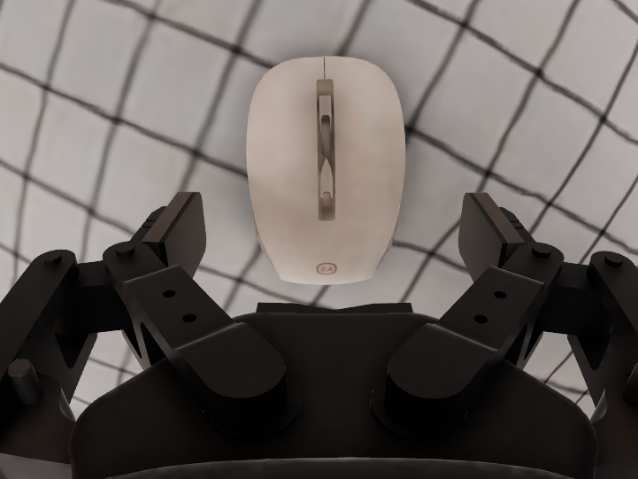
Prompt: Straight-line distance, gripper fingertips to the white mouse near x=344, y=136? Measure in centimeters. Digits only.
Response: 2.7

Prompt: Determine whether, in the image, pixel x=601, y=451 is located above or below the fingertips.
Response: below

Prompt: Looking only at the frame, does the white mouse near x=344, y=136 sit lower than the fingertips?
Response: no

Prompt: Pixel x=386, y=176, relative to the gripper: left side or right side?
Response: right

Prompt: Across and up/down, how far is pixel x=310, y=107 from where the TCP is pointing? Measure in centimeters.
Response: left 0.8, up 3.1

